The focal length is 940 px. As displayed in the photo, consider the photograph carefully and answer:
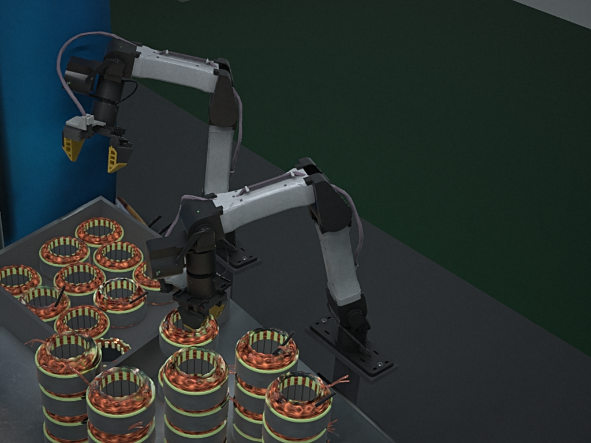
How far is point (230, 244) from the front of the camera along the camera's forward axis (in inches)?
87.50

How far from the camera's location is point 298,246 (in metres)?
3.593

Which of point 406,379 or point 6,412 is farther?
point 406,379

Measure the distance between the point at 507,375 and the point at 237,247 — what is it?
1.216 metres

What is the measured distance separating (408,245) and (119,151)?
1841 millimetres

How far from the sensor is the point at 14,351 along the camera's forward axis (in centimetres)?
196.0

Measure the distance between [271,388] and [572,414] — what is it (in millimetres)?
1656

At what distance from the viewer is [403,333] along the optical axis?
319.9 centimetres

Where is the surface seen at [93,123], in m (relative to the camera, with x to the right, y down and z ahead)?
(-0.426, -0.206, 1.990)

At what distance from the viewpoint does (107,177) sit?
7.533 ft

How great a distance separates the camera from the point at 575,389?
3.028 meters

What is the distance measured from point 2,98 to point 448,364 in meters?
1.718

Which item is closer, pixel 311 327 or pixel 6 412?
pixel 6 412

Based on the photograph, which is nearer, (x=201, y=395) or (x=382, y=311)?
(x=201, y=395)

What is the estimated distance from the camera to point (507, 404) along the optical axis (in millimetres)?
2947

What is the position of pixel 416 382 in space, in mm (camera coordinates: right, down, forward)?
(386, 513, 2999)

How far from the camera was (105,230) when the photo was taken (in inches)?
89.49

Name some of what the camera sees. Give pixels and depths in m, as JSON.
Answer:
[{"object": "stator", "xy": [295, 422], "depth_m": 1.539}]
